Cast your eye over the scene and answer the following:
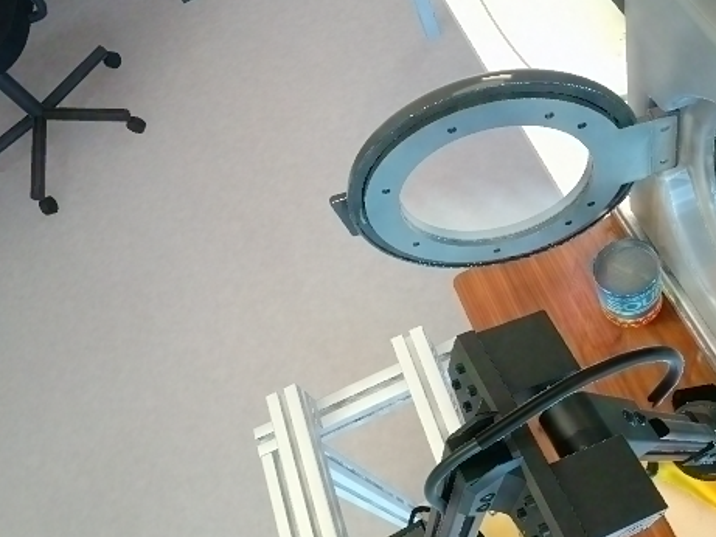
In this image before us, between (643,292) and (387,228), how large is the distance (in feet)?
0.835

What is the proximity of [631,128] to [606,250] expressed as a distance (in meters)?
0.182

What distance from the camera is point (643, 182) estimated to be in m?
0.647

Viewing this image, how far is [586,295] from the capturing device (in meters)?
0.756

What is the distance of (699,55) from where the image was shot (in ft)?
1.384

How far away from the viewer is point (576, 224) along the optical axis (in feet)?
2.140

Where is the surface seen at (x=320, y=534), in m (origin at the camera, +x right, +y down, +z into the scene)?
(-0.037, 0.268, 0.712)

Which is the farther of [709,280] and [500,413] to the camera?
[709,280]

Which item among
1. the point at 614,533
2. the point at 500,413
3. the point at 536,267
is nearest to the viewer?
the point at 614,533

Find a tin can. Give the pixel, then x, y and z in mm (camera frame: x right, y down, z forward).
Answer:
[648,298], at (285, 30, 671)

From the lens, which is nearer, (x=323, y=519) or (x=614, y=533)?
(x=614, y=533)

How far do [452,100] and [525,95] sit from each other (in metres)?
0.053

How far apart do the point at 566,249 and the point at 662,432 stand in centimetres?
47.4

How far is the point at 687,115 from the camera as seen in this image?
542 mm

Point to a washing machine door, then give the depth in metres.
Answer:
(524, 185), 0.604 metres

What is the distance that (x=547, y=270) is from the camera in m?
0.786

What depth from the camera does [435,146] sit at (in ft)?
1.767

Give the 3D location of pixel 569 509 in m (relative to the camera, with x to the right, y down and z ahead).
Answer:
(0.083, 0.095, 0.270)

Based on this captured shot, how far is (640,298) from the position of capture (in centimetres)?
66.4
